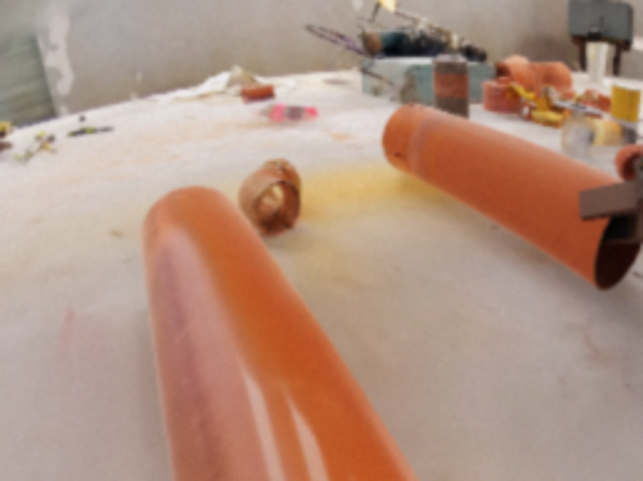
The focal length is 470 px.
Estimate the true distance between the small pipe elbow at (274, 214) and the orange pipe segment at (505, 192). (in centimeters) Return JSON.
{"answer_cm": 29.3}
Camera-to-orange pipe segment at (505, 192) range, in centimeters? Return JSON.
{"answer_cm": 49.0}
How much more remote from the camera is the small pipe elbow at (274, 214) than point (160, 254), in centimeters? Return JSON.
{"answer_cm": 28.2}
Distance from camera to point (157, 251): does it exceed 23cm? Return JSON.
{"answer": true}
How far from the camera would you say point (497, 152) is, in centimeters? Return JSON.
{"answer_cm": 50.9}
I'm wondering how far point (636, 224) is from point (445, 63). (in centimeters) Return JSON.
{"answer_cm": 47.2}
